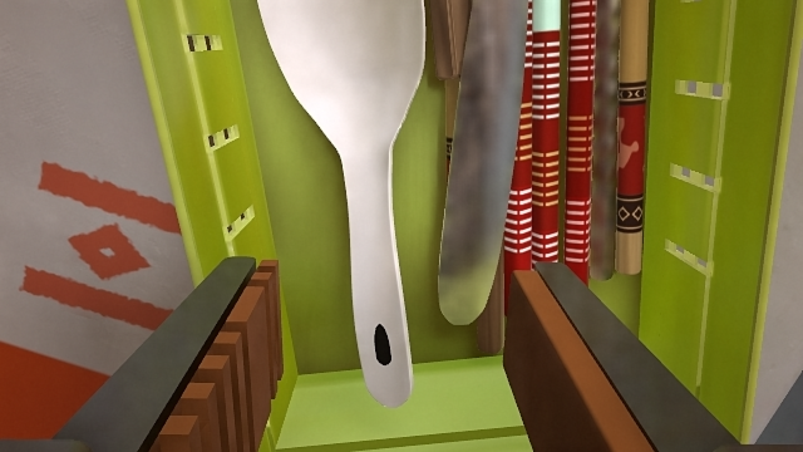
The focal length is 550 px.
does the gripper need to shift left to line up with the tan decorated chopstick at 638,40
Return a boolean. false
does the gripper need to shift left to line up with the large steel spoon at 489,182
Return a boolean. false
does the gripper need to shift left to line up with the brown wooden chopstick at 496,317
Return a boolean. false
does the gripper need to shift left to line up with the steel chopstick at 604,197
Return a boolean. false
does the gripper need to shift left to line up with point 700,266
Return a boolean. false
does the gripper need to shift left to line up with point 496,21
Return a boolean. false
need to line up on the white spoon at 354,40, how much each way
In mm, please. Use signs: + is right and down. -9, -35
How far would my fingertips travel in a straight line to get to point 389,74? In mm, please. 77
